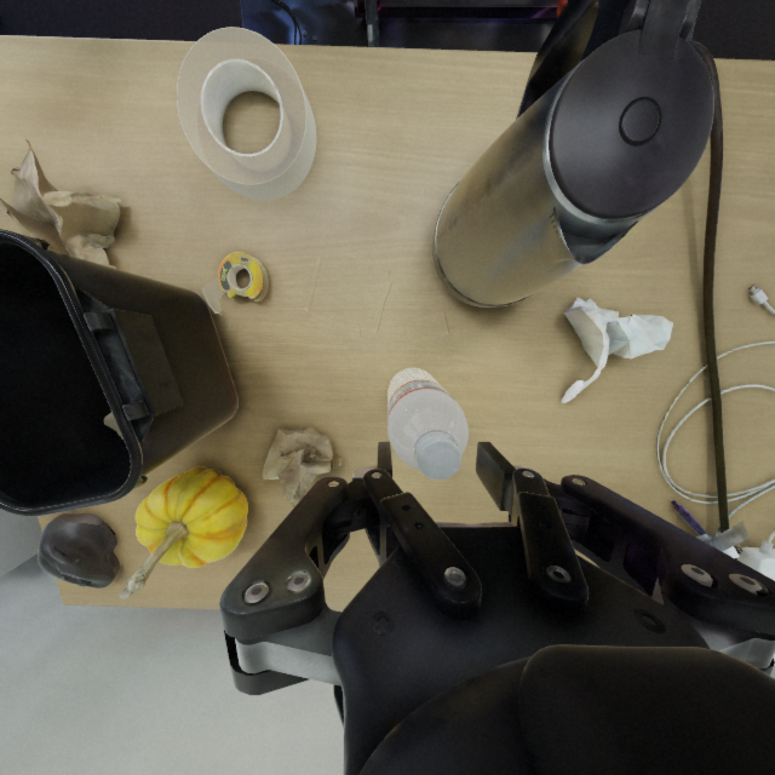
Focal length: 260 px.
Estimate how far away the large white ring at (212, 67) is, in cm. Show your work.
Real size ≈ 12.5 cm
Opposite edges: (190, 142), (302, 86)
Apparent size = √((302 - 190)² + (142 - 86)²) = 125 px
Depth = focal length × real size / apparent size = 260 × 12.5 / 125 = 26.0 cm
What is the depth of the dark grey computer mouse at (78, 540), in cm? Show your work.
Real size ≈ 9.7 cm
Opposite edges: (78, 513), (78, 584)
Apparent size = 584 - 513 = 71 px
Depth = focal length × real size / apparent size = 260 × 9.7 / 71 = 35.5 cm
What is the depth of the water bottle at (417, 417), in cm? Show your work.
Real size ≈ 5.6 cm
Opposite edges: (387, 428), (457, 403)
Apparent size = √((457 - 387)² + (428 - 403)²) = 74 px
Depth = focal length × real size / apparent size = 260 × 5.6 / 74 = 19.7 cm
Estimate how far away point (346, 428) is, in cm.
36.0
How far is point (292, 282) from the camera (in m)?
0.32
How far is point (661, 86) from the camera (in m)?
0.12
